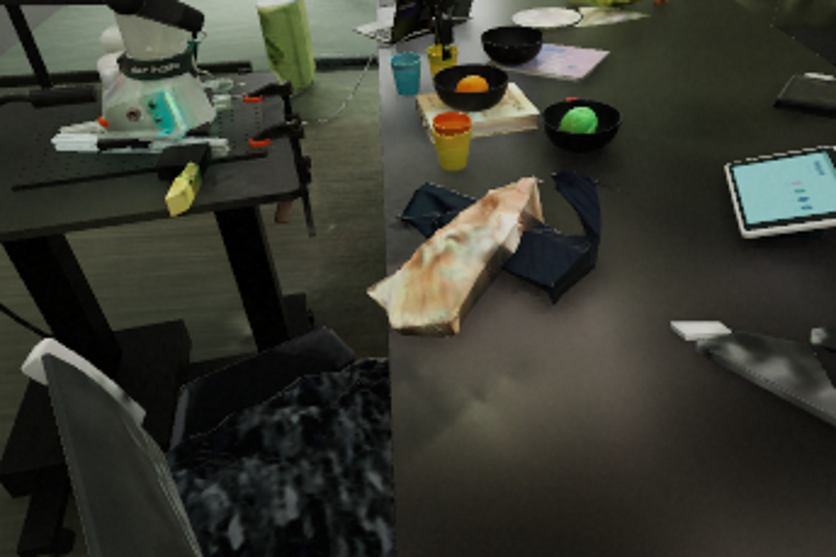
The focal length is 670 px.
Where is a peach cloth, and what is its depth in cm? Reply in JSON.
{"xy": [445, 300], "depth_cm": 98.2}
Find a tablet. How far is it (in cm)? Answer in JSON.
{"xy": [795, 207], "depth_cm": 112.3}
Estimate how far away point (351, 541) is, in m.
0.747
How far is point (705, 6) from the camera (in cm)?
220.3
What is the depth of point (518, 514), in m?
0.744
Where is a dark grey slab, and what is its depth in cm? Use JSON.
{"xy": [803, 88], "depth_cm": 158.8}
